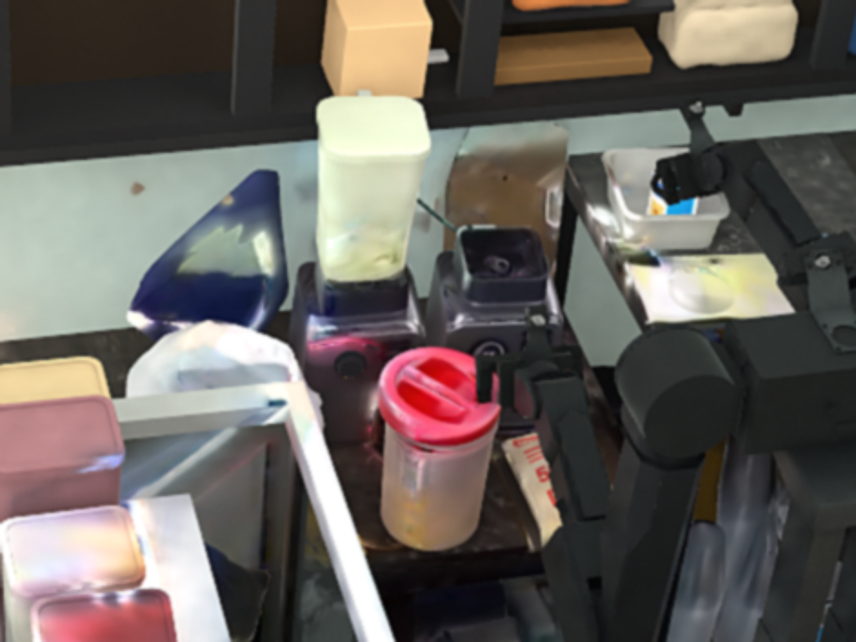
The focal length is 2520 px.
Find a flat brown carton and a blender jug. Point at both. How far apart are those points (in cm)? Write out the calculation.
Flat brown carton: pixel (560, 64), depth ≈ 359.9 cm
Blender jug: pixel (351, 177), depth ≈ 335.9 cm
Difference across the image ≈ 32.9 cm
Depth difference = 359.9 - 335.9 = 24.0 cm
Distance = √(difference across the image² + depth difference²) = √(32.9² + 24.0²) = 40.7 cm
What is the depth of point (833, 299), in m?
2.972
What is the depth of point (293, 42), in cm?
353.7
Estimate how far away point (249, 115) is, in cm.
345.0
